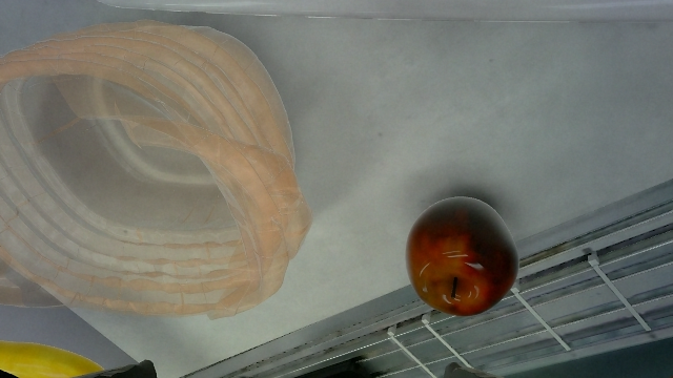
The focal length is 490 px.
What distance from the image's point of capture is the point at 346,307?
19.92 inches

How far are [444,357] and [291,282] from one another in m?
0.175

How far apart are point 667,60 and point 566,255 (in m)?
0.175

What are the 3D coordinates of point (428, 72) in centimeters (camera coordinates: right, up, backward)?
(6.2, 7.8, -33.1)

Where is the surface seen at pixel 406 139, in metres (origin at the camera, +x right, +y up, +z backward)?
(0.052, 0.037, -0.367)

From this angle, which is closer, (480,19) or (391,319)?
(480,19)

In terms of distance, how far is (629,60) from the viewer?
28.7cm

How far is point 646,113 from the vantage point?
0.990 ft

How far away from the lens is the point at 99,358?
30.78 inches

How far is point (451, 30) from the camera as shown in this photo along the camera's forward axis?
310mm

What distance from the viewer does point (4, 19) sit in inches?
16.79

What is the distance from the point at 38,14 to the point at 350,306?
383 mm

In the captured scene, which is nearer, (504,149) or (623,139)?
(623,139)

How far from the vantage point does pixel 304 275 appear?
49.8 cm

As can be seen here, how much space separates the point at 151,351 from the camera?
709 millimetres

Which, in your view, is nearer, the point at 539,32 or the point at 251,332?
the point at 539,32

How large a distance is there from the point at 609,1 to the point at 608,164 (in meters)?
0.178
